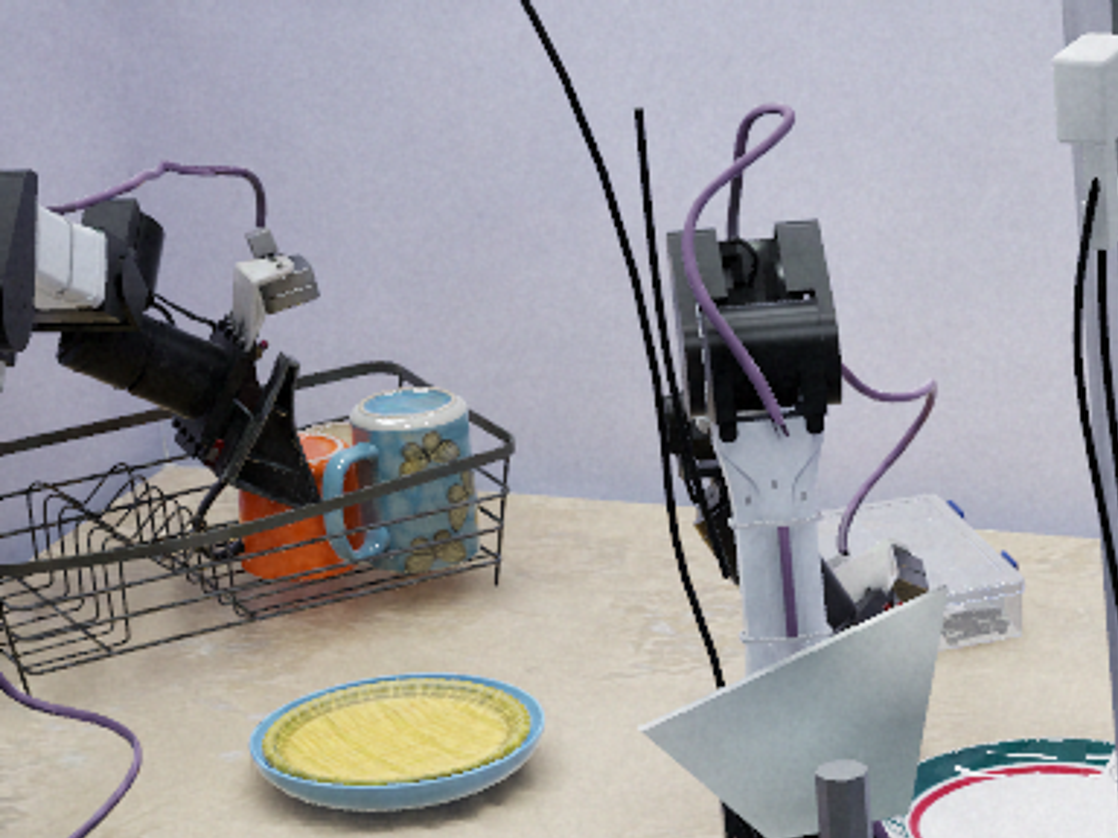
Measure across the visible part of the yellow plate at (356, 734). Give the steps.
Actual span: about 17.9 cm
Edges: (262, 745), (532, 718)
Span in the image = sqrt((532 - 262)^2 + (745 - 718)^2) = 271 px
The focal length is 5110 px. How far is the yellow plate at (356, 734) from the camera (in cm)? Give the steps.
Distance = focal length * actual span / span in the image = 5110 * 17.9 / 271 = 337.5 cm
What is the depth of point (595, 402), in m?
3.892
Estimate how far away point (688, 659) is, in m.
3.567
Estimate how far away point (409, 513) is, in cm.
366.1
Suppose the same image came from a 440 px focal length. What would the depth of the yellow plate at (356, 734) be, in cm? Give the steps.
Distance = focal length * actual span / span in the image = 440 * 17.9 / 271 = 29.1 cm
